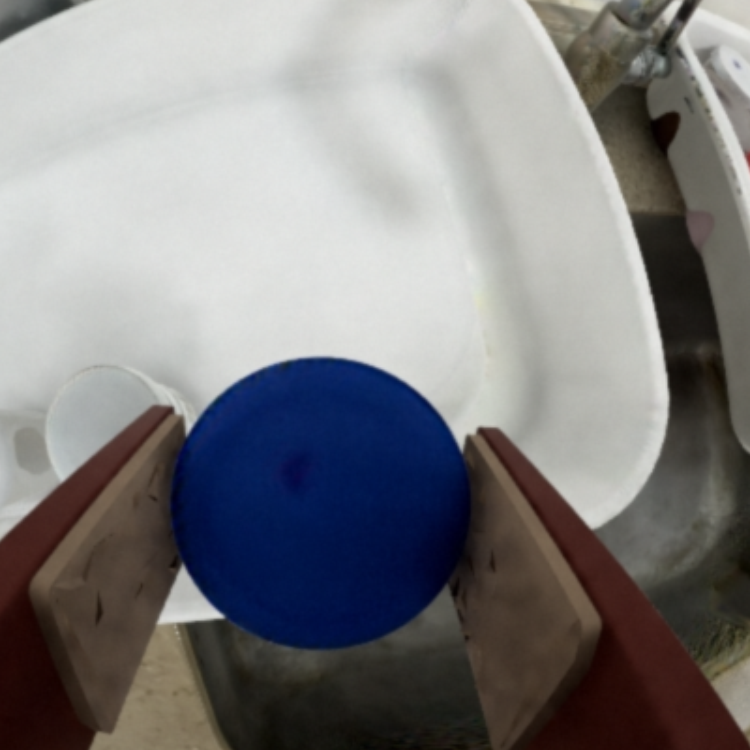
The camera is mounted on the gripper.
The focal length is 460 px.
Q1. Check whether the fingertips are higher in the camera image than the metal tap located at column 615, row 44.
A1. No.

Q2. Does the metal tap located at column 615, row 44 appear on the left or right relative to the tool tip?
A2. For the metal tap located at column 615, row 44, it's right.

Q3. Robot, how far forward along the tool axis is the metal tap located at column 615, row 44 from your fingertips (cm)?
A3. Roughly 10.0 centimetres.

